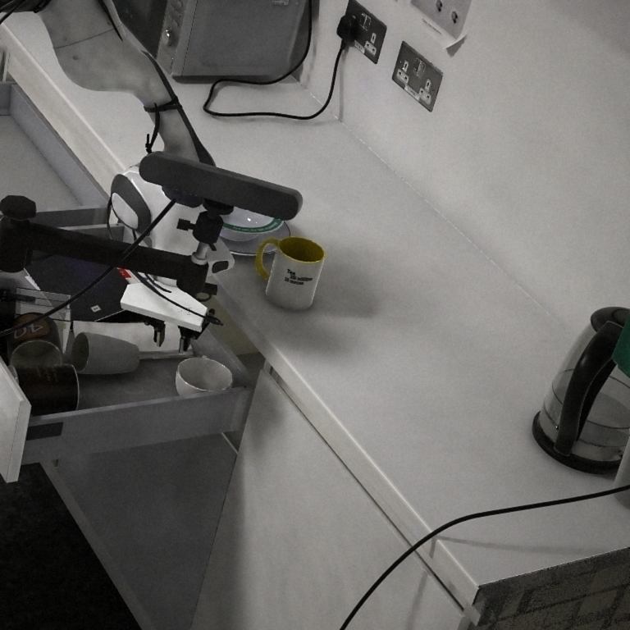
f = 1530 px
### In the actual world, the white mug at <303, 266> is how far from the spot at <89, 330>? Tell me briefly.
Just about 44 cm.

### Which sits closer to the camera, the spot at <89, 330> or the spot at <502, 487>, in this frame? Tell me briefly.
The spot at <502, 487>.

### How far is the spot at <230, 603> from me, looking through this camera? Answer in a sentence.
The depth is 267 cm.

